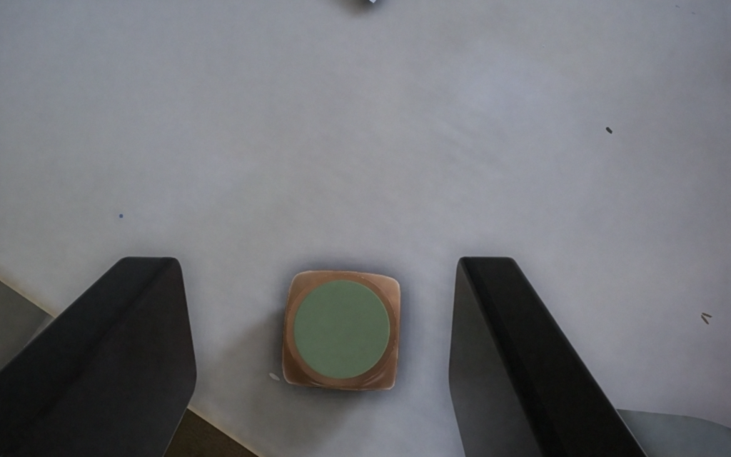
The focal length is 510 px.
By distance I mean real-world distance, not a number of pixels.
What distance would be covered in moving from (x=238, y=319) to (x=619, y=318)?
0.079m

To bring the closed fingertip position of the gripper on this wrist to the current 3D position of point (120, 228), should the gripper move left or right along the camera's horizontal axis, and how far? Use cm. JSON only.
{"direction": "left", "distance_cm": 4.7}

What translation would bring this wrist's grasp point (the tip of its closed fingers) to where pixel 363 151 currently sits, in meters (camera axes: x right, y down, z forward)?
(0.006, -0.031, 0.041)

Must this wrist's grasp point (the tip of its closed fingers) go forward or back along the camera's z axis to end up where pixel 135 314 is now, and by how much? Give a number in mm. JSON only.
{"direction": "back", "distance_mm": 18}

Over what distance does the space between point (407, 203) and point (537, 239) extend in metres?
0.029

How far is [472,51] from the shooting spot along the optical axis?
0.392ft

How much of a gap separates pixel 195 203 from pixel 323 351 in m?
0.048

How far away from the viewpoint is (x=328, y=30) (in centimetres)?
12.0

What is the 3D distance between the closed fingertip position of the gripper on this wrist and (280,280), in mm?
37

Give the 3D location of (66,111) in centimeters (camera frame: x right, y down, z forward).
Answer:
(-6.8, -2.7, 11.5)

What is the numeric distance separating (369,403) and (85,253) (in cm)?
6.8

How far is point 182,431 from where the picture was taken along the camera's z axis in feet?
3.650

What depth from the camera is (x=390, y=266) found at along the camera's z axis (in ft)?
0.352

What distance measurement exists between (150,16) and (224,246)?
60 mm

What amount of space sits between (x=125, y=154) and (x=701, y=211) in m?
0.128

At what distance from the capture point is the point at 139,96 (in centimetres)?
11.6

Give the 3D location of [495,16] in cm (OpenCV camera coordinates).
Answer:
(3.1, -5.1, 12.2)

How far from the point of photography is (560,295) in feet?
0.348

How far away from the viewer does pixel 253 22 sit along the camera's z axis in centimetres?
12.1

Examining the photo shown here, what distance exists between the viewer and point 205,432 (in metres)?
1.113

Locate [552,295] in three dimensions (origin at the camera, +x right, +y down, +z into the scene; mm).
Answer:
(39, 14, 106)

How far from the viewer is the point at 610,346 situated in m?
0.104
